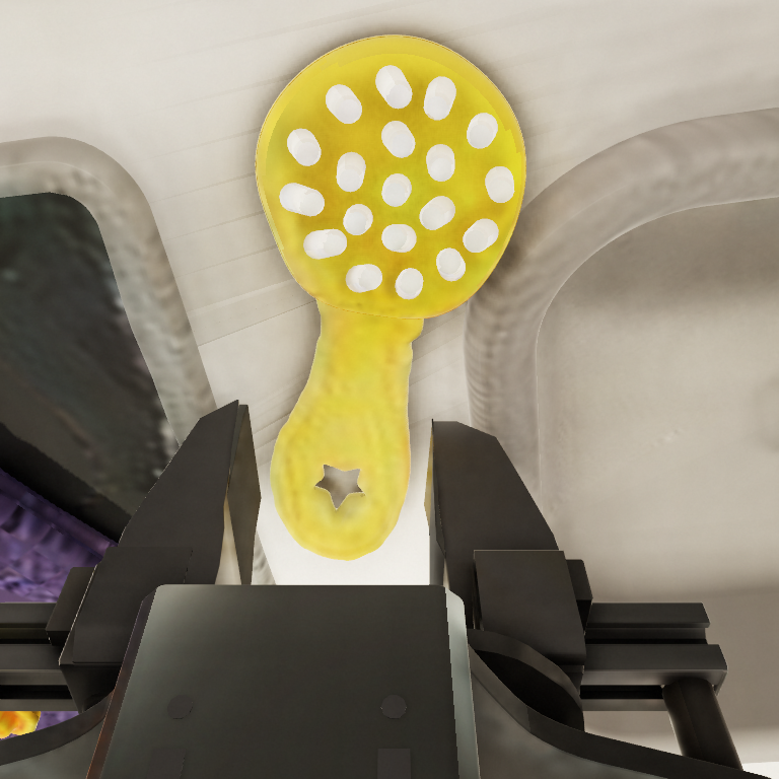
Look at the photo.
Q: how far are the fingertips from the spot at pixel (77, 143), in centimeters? 6.5
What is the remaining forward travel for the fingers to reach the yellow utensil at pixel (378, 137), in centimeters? 0.6
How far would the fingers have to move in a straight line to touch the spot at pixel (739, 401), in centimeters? 13.4
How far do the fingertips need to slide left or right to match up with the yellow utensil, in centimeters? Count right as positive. +0.6
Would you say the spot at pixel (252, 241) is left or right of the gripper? left
